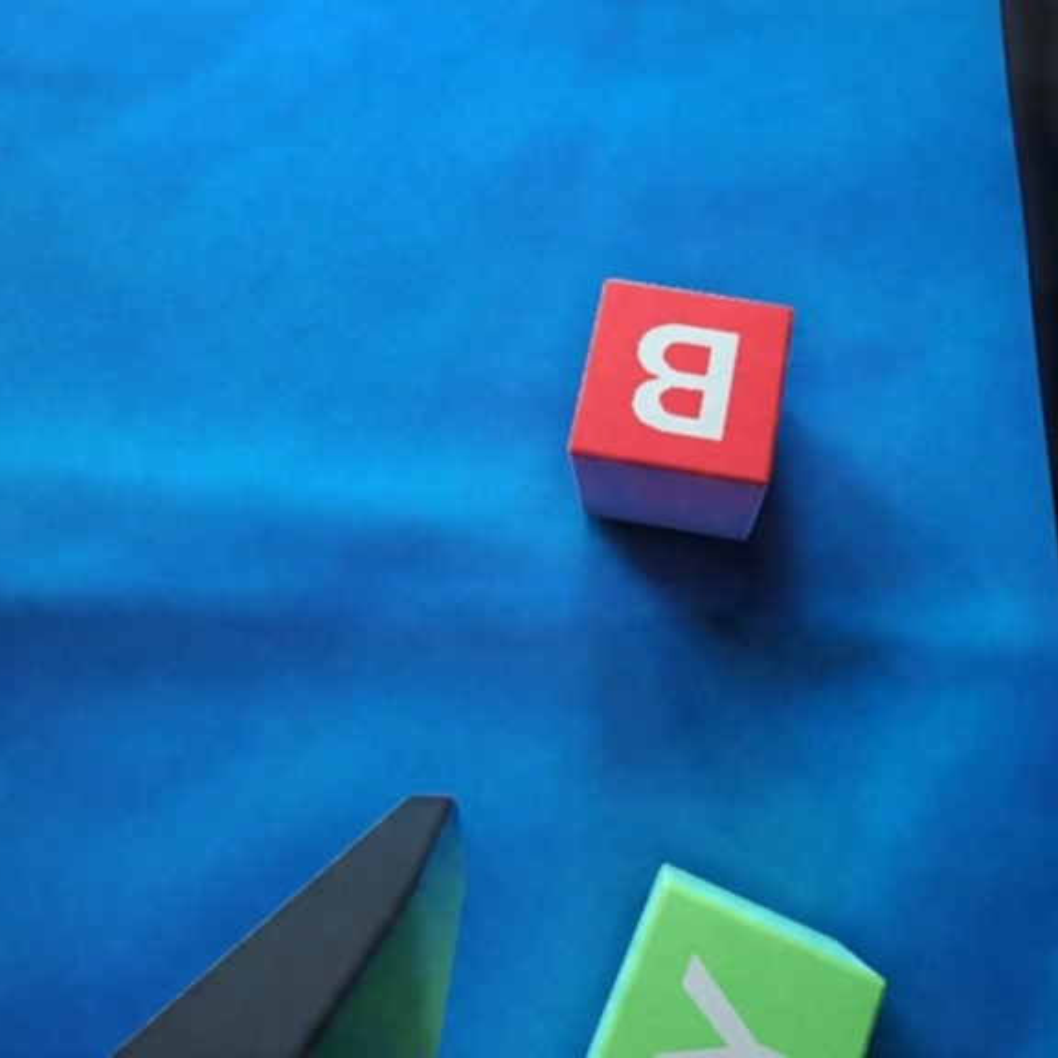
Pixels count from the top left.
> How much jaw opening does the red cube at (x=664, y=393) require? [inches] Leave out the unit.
1.2
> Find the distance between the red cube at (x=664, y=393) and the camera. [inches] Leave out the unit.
5.1
